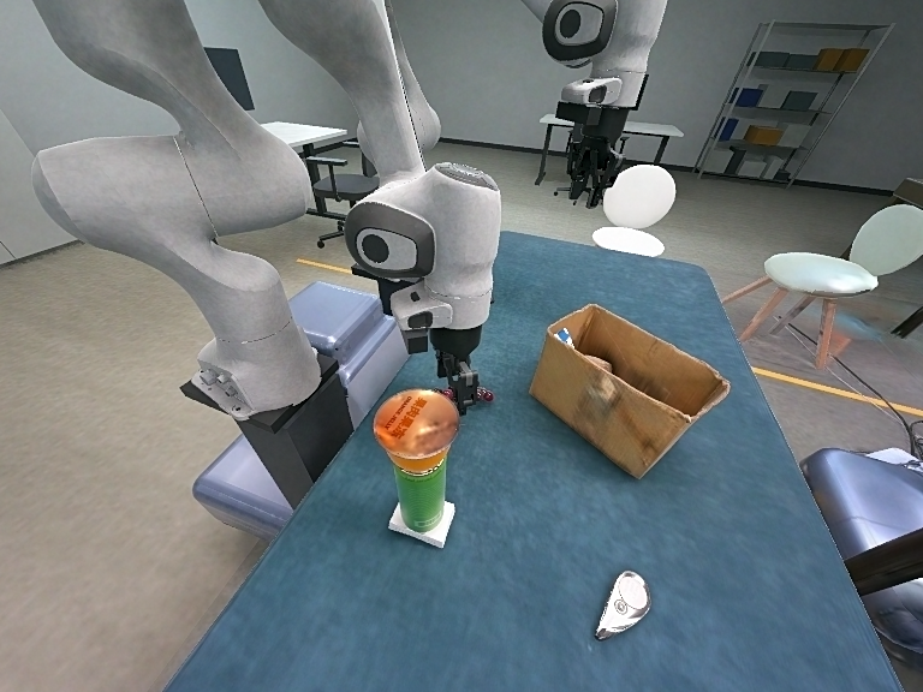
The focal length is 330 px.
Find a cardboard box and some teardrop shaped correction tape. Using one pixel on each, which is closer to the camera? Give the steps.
Cardboard box: pixel (641, 399), depth ~ 45.0 cm
Teardrop shaped correction tape: pixel (626, 600), depth ~ 38.7 cm
Compare the depths: 38.7 < 45.0
Closer to the camera: teardrop shaped correction tape
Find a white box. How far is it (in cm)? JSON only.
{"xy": [396, 523], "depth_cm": 42.9}
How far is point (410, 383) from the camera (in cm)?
64.3
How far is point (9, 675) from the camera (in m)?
0.839
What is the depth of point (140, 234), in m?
0.348
